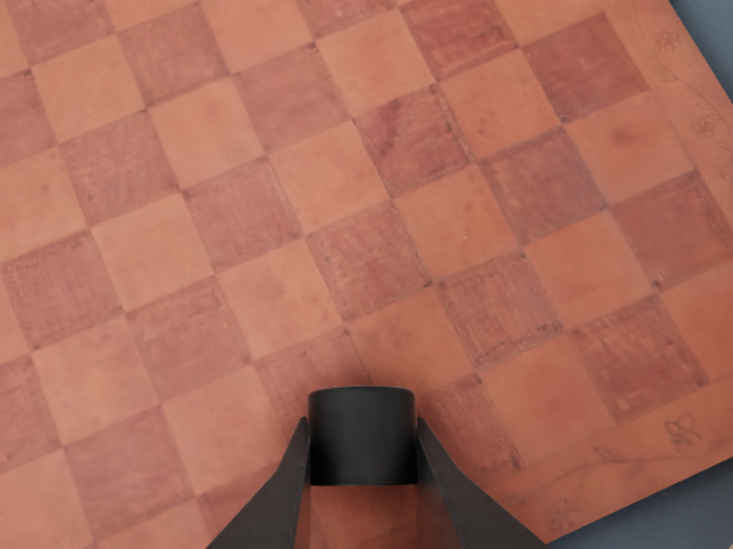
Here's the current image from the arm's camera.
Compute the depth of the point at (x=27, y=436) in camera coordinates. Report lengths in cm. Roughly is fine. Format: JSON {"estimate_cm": 20}
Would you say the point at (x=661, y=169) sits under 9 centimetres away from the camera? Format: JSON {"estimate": false}
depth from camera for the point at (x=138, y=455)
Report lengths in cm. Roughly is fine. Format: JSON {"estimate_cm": 20}
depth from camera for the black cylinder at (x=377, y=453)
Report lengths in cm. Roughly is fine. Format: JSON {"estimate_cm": 17}
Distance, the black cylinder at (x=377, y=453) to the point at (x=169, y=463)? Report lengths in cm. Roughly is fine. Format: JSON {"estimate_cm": 7}
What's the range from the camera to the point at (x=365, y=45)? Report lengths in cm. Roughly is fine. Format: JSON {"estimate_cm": 23}
